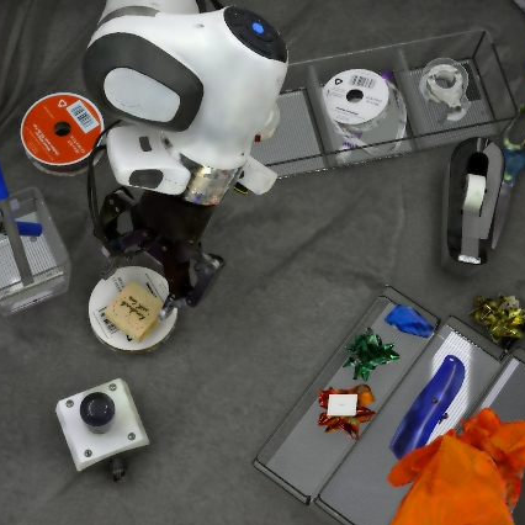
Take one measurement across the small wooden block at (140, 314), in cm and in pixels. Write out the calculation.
Actual span ≈ 5.3 cm
Edges: (117, 297), (155, 326)
Span in the image = √((155 - 117)² + (326 - 297)²) = 48 px
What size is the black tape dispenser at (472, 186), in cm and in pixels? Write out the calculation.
Actual span ≈ 16.4 cm
Edges: (455, 274), (482, 136)
Span in the image = √((482 - 455)² + (274 - 136)²) = 141 px
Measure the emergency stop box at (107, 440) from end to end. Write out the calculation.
Actual span ≈ 10.4 cm
Edges: (88, 389), (123, 481)
Span in the image = √((123 - 88)² + (481 - 389)²) = 98 px
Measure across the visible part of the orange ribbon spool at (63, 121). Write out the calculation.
Actual span ≈ 10.3 cm
Edges: (44, 172), (75, 93)
Span in the image = √((75 - 44)² + (172 - 93)²) = 85 px
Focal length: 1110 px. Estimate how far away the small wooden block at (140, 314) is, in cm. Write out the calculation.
Distance from the camera = focal length · actual span / span in the image = 1110 · 5.3 / 48 = 122.6 cm
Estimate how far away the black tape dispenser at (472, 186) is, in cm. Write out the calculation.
Distance from the camera = focal length · actual span / span in the image = 1110 · 16.4 / 141 = 129.1 cm
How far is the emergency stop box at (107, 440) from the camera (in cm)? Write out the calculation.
Distance from the camera = focal length · actual span / span in the image = 1110 · 10.4 / 98 = 117.8 cm
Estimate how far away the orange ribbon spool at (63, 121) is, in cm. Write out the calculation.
Distance from the camera = focal length · actual span / span in the image = 1110 · 10.3 / 85 = 134.5 cm
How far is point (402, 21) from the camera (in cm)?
141.8
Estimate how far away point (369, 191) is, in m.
1.332
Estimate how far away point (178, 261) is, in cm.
114.8
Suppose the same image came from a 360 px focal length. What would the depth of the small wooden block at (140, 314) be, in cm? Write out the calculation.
Distance from the camera = focal length · actual span / span in the image = 360 · 5.3 / 48 = 39.8 cm
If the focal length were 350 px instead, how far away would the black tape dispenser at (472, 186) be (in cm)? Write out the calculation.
Distance from the camera = focal length · actual span / span in the image = 350 · 16.4 / 141 = 40.7 cm
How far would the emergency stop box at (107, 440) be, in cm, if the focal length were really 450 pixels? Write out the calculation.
Distance from the camera = focal length · actual span / span in the image = 450 · 10.4 / 98 = 47.8 cm
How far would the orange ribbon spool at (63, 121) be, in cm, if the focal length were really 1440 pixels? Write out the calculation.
Distance from the camera = focal length · actual span / span in the image = 1440 · 10.3 / 85 = 174.5 cm
